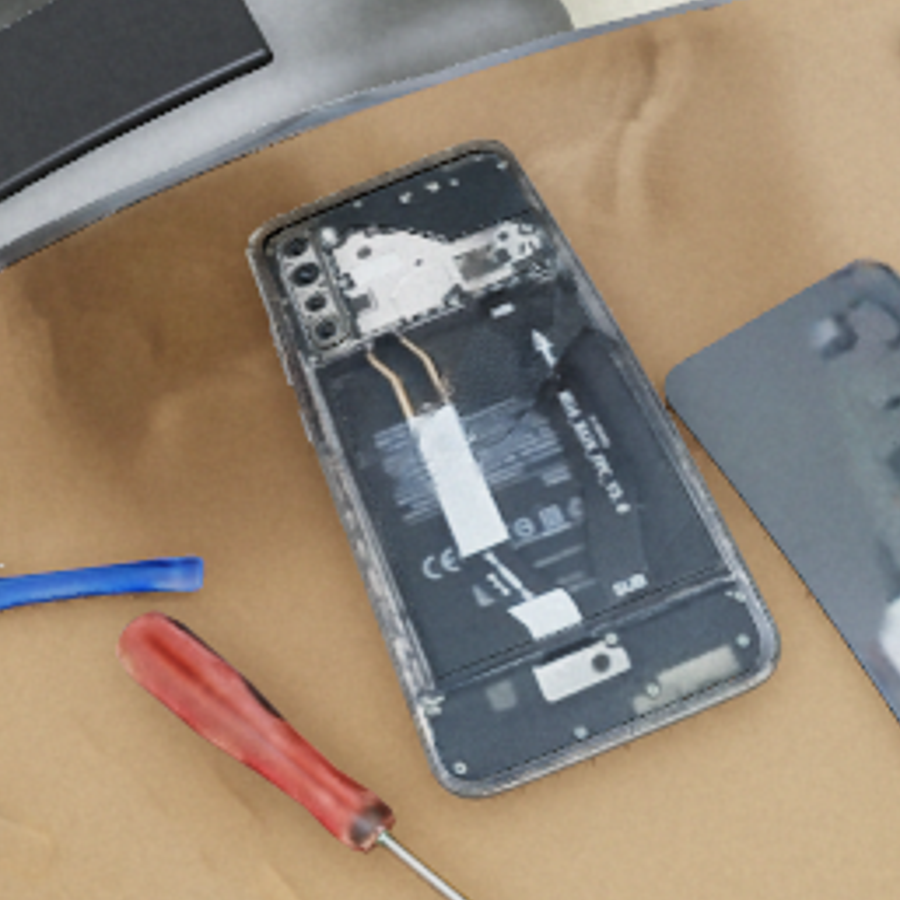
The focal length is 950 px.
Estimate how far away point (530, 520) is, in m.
0.20
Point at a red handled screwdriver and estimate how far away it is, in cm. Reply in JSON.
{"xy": [201, 670], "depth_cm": 19.5}
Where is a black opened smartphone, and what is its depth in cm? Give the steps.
Position in the image: (492, 358)
Endpoints: (340, 524), (658, 397)
Size in pixels = √((658 − 340)² + (524 − 397)²) = 342 px
True size ≈ 7.6 cm
Distance = focal length × true size / size in pixels = 950 × 7.6 / 342 = 21.1 cm
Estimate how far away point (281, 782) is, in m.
0.19
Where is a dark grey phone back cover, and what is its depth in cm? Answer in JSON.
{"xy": [824, 457], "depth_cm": 19.2}
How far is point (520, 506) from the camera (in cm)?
19.8
